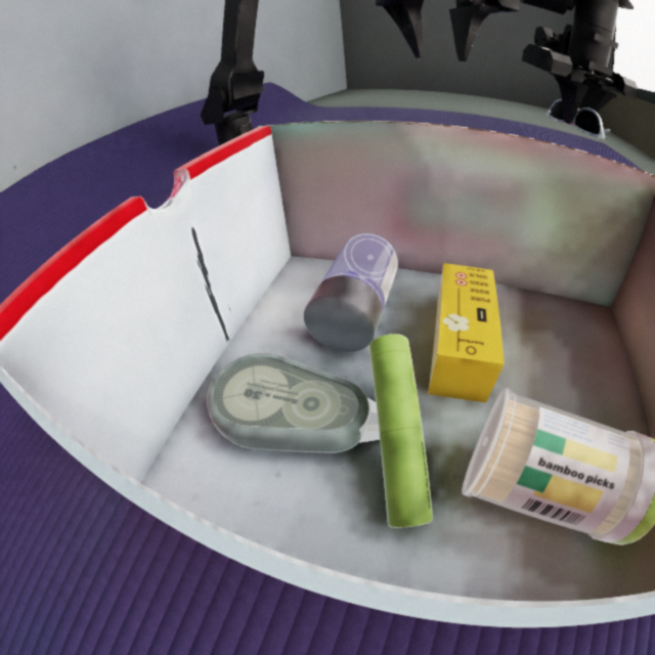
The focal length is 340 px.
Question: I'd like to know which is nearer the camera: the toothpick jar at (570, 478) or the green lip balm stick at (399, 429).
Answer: toothpick jar

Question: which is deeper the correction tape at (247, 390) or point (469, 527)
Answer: correction tape at (247, 390)

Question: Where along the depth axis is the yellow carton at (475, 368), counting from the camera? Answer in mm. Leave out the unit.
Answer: 138

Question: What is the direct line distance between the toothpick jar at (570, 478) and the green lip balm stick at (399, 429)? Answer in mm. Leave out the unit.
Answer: 64

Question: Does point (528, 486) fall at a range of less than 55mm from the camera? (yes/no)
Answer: no

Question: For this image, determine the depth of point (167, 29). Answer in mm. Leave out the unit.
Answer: 480

